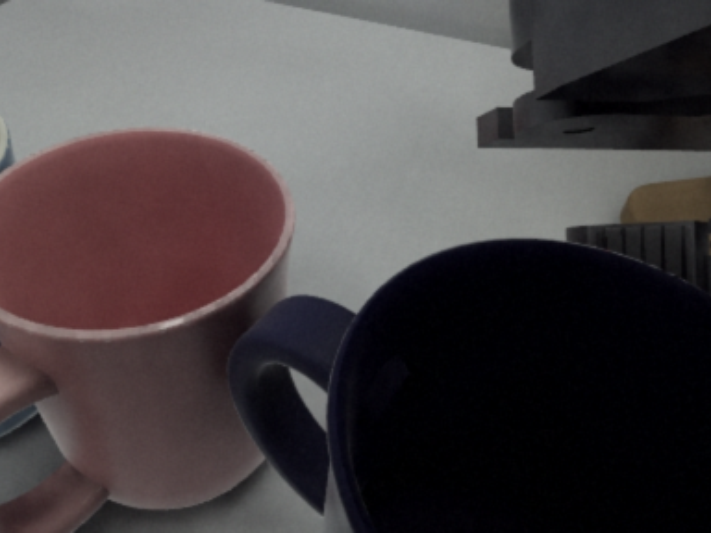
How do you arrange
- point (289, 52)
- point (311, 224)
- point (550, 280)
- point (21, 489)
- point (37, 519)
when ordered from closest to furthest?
point (550, 280)
point (37, 519)
point (21, 489)
point (311, 224)
point (289, 52)

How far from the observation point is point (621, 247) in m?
0.124

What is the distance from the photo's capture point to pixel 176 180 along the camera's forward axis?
0.592 ft

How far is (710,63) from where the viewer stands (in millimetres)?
43

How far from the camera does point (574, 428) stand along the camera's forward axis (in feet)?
0.472

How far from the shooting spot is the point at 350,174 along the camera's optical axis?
32.4 centimetres

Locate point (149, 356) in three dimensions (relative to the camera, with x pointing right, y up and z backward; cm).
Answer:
(-4.4, -1.9, -12.3)

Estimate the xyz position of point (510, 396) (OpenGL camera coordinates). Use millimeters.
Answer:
(39, -33, -147)

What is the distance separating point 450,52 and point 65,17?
30.2cm

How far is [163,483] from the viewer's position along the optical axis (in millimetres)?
163

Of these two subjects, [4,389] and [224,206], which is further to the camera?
[224,206]

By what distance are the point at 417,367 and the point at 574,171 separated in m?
0.256

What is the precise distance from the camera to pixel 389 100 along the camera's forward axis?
389mm

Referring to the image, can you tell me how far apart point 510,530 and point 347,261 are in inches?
5.60

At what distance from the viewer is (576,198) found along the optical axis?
32.4 cm

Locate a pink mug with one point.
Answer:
(137,352)

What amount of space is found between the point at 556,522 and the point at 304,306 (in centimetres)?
10.1

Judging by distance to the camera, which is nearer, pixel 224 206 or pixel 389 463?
pixel 389 463
